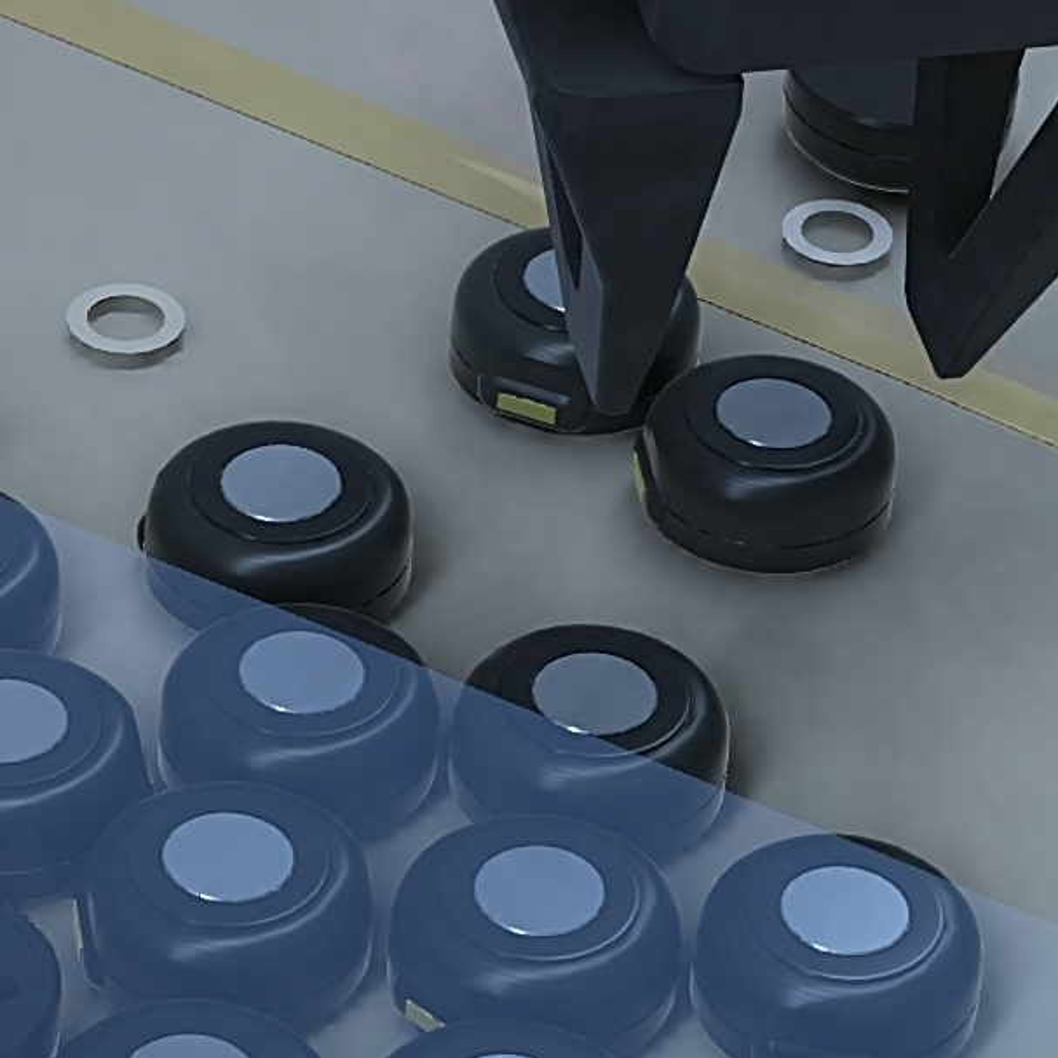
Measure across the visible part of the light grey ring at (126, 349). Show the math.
Real size ≈ 1.4 cm
Edge pixels: (66, 319), (184, 319)
Size in the image = 184 - 66 = 118 px
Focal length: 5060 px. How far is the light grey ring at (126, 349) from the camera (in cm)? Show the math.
Depth = focal length · real size / size in the image = 5060 · 1.4 / 118 = 60.0 cm
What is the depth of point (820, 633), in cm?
57.0
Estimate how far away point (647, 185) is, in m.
0.507
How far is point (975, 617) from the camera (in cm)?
57.5
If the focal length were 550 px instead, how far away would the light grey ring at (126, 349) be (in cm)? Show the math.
Depth = focal length · real size / size in the image = 550 · 1.4 / 118 = 6.5 cm
